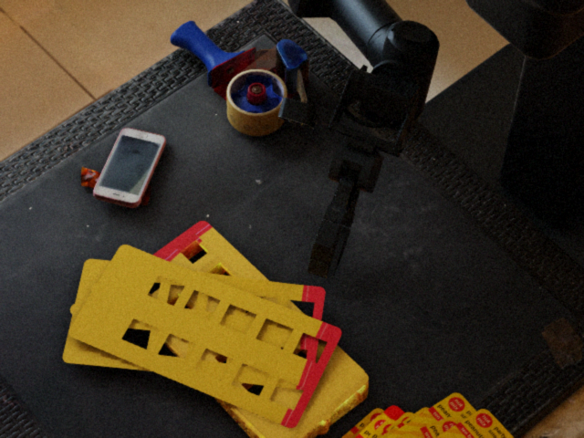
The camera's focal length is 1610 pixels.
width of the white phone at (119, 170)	0.07 m
